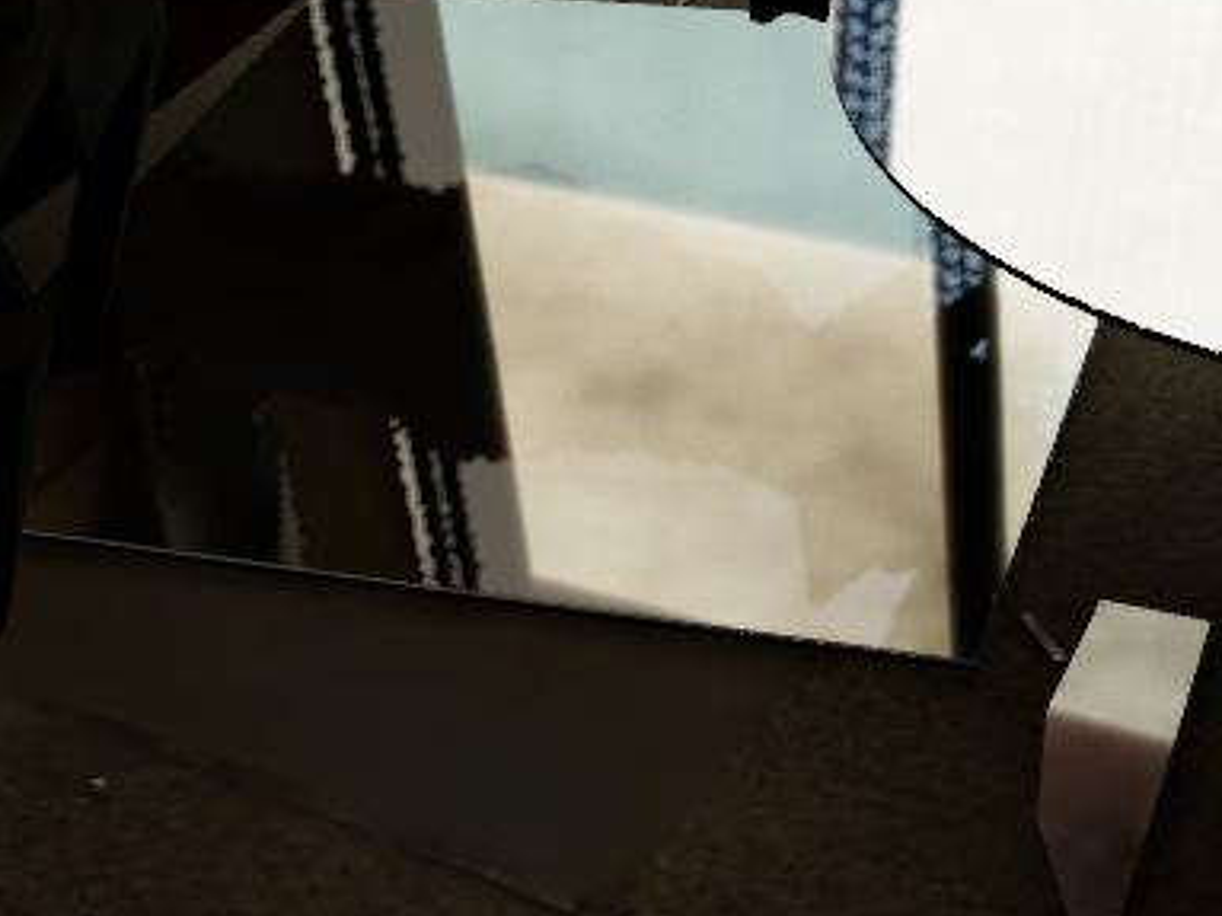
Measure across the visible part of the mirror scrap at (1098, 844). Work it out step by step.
Real size ≈ 2.4 cm
Edges: (1037, 826), (1145, 858)
Size in pixels = sqrt((1145 - 1037)^2 + (858 - 826)^2) = 113 px
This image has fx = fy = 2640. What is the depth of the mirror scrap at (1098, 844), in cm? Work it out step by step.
Depth = focal length * real size / size in pixels = 2640 * 2.4 / 113 = 56.1 cm
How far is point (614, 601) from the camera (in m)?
0.655
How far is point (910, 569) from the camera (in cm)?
65.2
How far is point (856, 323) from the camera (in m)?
0.741
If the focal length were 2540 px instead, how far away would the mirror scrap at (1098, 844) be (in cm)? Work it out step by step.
Depth = focal length * real size / size in pixels = 2540 * 2.4 / 113 = 53.9 cm
